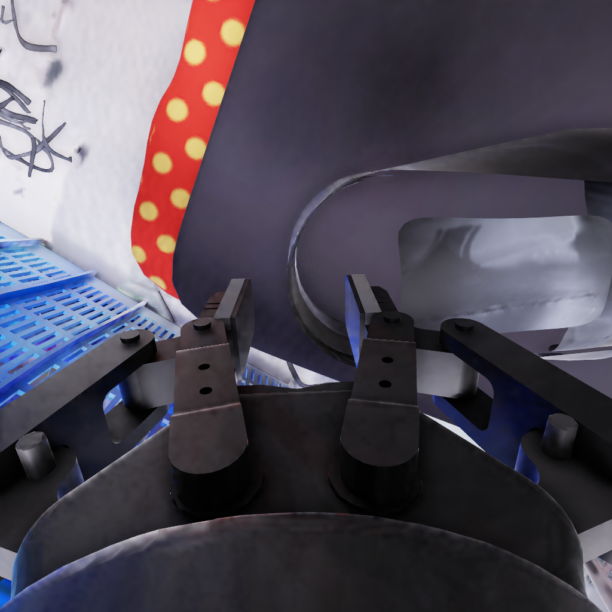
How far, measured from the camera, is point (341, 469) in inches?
2.63

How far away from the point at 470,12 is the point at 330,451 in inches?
9.12

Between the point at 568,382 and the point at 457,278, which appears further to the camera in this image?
the point at 457,278

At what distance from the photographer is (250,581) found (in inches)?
1.09

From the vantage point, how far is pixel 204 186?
0.235 metres

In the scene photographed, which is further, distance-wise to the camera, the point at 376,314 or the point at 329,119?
the point at 329,119

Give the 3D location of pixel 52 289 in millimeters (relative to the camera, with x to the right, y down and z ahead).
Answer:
(-221, -14, 369)

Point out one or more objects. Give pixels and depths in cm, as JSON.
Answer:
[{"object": "blue plastic basket", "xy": [56, 266], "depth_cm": 42.0}]

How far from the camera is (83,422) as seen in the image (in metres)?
0.093

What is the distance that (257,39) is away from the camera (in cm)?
21.5

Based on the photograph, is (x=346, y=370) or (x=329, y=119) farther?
(x=346, y=370)

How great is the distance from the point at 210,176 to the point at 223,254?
0.044 meters

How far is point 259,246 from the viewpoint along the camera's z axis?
24.3 cm

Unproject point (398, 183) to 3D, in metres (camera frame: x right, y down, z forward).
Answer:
(0.051, -0.067, 0.233)

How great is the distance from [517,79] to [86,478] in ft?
0.836

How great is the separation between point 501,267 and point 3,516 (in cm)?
17.4

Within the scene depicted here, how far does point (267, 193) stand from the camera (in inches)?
9.23

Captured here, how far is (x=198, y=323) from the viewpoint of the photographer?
4.64 inches
